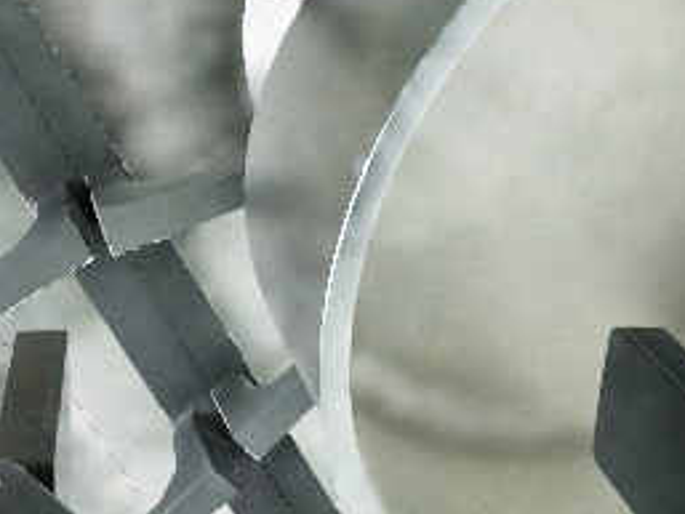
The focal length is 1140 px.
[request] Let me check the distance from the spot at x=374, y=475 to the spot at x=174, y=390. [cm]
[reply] Approximately 9.6 centimeters.
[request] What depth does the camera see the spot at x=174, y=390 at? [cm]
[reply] It's 32.4 centimeters away.
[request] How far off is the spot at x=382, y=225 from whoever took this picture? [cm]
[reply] Somewhere near 28.4 centimeters.
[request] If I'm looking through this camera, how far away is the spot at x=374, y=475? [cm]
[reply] Close to 24.6 centimeters.
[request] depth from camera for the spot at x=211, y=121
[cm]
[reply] That's 34.6 centimeters.
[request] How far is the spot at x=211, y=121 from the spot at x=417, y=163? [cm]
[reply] That's roughly 8.9 centimeters.
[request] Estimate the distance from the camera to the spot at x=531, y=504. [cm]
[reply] It's about 28.5 centimeters away.
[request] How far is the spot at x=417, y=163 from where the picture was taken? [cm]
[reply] Depth: 28.1 centimeters.
